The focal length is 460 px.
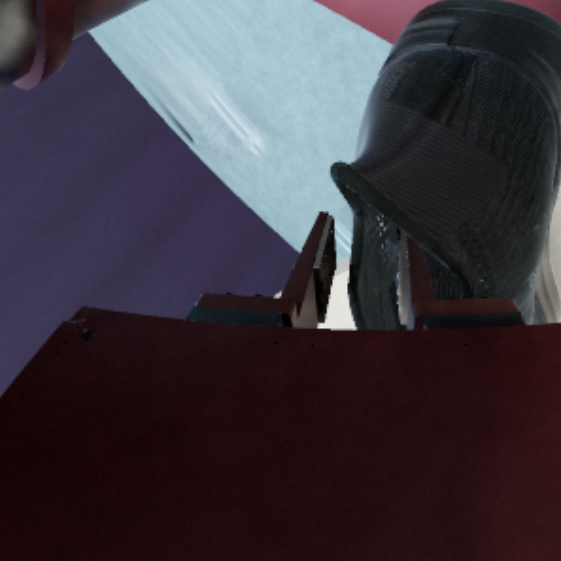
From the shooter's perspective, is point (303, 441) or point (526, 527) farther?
point (303, 441)

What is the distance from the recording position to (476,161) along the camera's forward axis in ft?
0.359

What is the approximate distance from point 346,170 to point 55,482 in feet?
0.276

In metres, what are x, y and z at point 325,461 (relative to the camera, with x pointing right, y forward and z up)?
(0.006, 0.071, -0.030)

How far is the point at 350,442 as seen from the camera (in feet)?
0.241

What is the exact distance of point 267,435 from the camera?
0.077 metres

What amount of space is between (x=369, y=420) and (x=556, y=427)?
1.27 inches

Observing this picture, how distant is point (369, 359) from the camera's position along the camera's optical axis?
0.294ft

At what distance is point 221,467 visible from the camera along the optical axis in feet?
0.236

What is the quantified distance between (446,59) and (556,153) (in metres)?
0.053

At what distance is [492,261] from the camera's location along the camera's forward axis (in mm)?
125

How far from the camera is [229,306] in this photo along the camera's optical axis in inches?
4.51

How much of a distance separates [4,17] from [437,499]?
0.449ft

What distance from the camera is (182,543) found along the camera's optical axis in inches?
2.38

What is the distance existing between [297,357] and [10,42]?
109 millimetres

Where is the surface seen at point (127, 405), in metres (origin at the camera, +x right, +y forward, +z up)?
(-0.030, 0.085, -0.025)

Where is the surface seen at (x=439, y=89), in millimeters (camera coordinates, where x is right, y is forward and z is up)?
(43, 112, 52)

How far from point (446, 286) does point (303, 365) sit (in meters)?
0.108

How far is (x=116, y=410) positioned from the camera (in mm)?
84
